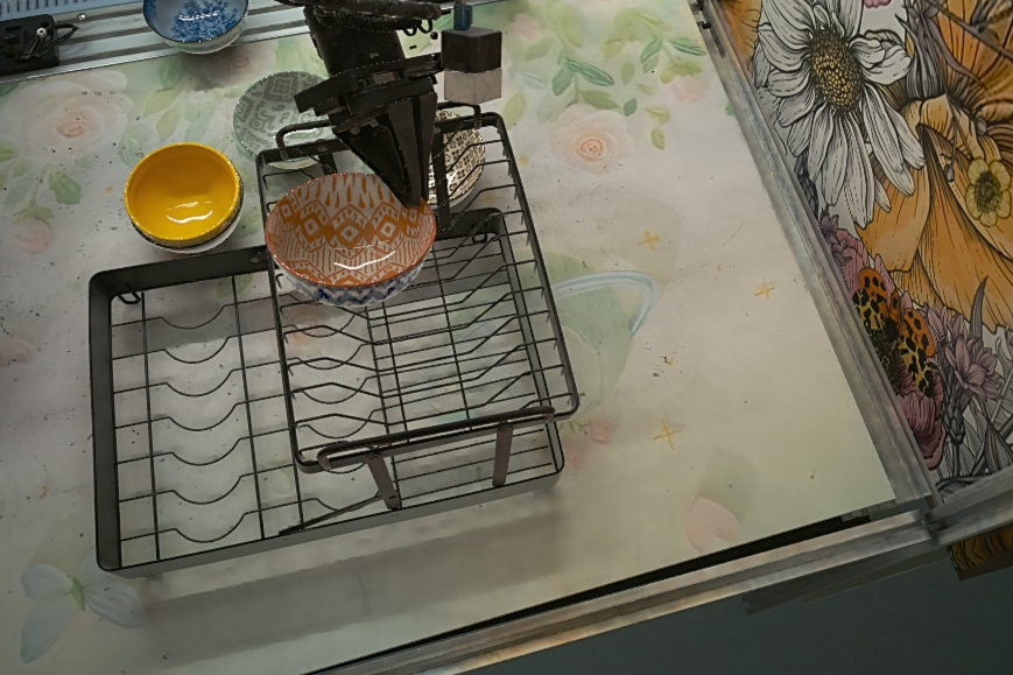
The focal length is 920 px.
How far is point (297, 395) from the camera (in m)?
0.911
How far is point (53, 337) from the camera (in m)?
0.924
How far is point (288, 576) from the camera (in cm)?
83.6
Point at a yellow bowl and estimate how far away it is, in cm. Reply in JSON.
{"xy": [205, 185], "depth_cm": 97.2}
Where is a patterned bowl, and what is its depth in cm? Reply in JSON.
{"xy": [381, 247], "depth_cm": 69.0}
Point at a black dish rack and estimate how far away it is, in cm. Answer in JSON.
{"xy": [99, 349], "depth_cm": 86.5}
